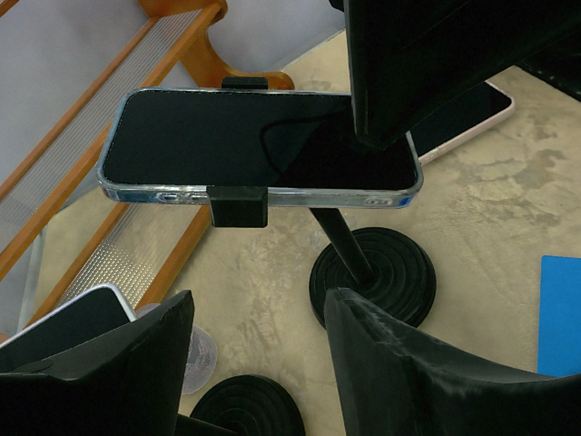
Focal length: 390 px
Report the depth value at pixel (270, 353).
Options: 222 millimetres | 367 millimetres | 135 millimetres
367 millimetres

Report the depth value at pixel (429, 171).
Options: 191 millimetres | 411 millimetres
411 millimetres

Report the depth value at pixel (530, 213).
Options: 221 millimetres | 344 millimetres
344 millimetres

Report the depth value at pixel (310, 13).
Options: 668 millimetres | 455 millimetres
668 millimetres

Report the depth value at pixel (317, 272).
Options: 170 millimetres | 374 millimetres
374 millimetres

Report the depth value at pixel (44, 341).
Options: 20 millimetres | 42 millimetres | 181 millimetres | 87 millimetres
181 millimetres

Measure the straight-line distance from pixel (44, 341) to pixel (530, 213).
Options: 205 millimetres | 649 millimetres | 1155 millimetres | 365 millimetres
365 millimetres

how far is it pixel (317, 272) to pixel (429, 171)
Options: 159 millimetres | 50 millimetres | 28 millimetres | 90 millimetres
159 millimetres

